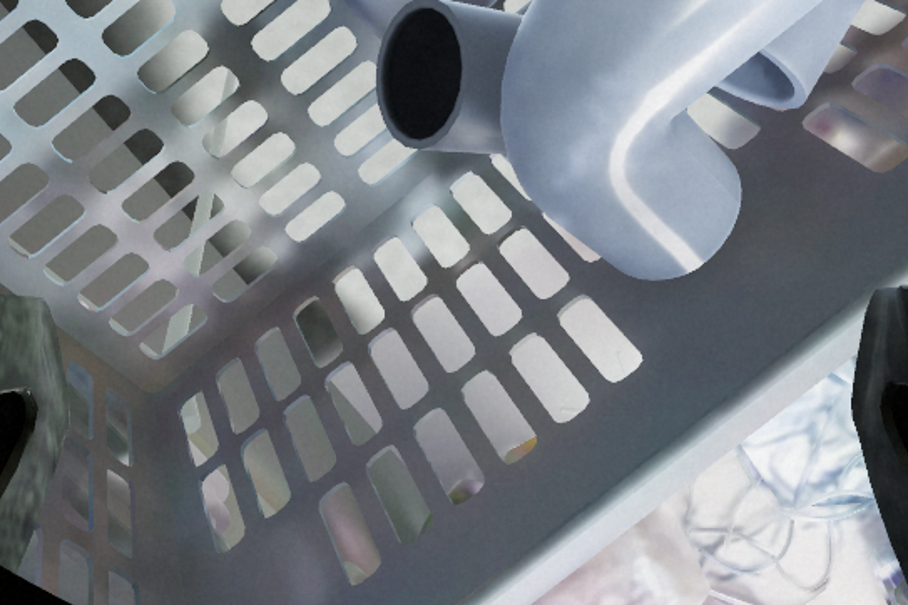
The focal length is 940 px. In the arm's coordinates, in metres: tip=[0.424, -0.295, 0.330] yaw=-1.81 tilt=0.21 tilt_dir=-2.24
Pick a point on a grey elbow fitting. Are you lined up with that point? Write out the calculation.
Grey elbow fitting: at (569, 132)
Spot straight below the gripper: (337, 2)
Offset right in the image ≈ 0.048 m
Offset up in the image ≈ -0.014 m
Image right, in the arm's axes = (cos(yaw), sin(yaw)) = (cos(-1.81), sin(-1.81)) = (-0.237, -0.972)
Image up, in the arm's axes = (-sin(yaw), cos(yaw)) = (0.972, -0.237)
Move = offset right * image right + offset up * image up = 0.048 * (-0.237, -0.972) + (-0.014) * (0.972, -0.237) = (-0.025, -0.043) m
Goal = tip + move = (0.424, -0.295) + (-0.025, -0.043) = (0.399, -0.338) m
Distance to move = sqrt((-0.025)^2 + (-0.043)^2) = 0.050 m
Lined up (within 0.02 m)? 0.050 >= 0.02, so no
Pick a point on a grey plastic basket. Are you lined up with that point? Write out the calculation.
Grey plastic basket: at (661, 420)
Spot straight below the gripper: (337, 2)
Offset right in the image ≈ 0.073 m
Offset up in the image ≈ -0.089 m
Image right, in the arm's axes = (cos(yaw), sin(yaw)) = (cos(-1.81), sin(-1.81)) = (-0.237, -0.972)
Image up, in the arm's axes = (-sin(yaw), cos(yaw)) = (0.972, -0.237)
Move = offset right * image right + offset up * image up = 0.073 * (-0.237, -0.972) + (-0.089) * (0.972, -0.237) = (-0.104, -0.050) m
Goal = tip + move = (0.424, -0.295) + (-0.104, -0.050) = (0.320, -0.345) m
Distance to move = sqrt((-0.104)^2 + (-0.050)^2) = 0.115 m
Lined up (within 0.02 m)? 0.115 >= 0.02, so no
